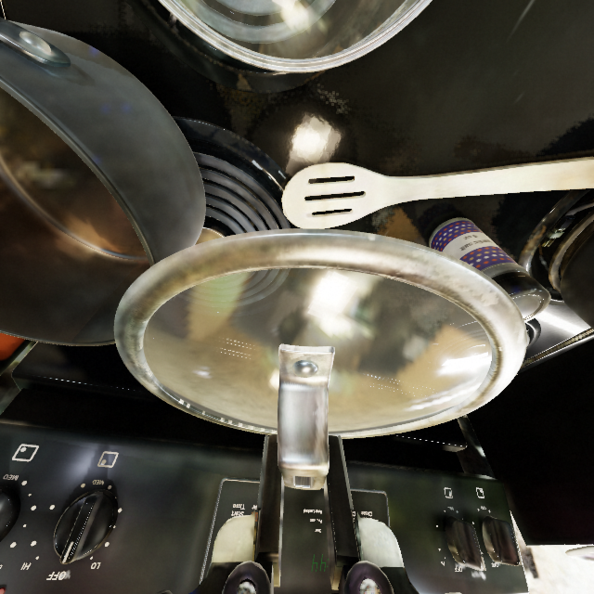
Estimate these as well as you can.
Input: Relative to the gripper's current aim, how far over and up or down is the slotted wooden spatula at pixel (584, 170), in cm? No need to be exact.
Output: I'd say 24 centimeters right and 11 centimeters up.
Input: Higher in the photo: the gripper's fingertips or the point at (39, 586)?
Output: The gripper's fingertips are higher in the photo.
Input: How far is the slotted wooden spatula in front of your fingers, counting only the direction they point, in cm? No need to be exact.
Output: 17 centimeters in the pointing direction.
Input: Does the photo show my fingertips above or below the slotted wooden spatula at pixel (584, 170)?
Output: In the photo, the fingertips are below the slotted wooden spatula at pixel (584, 170).
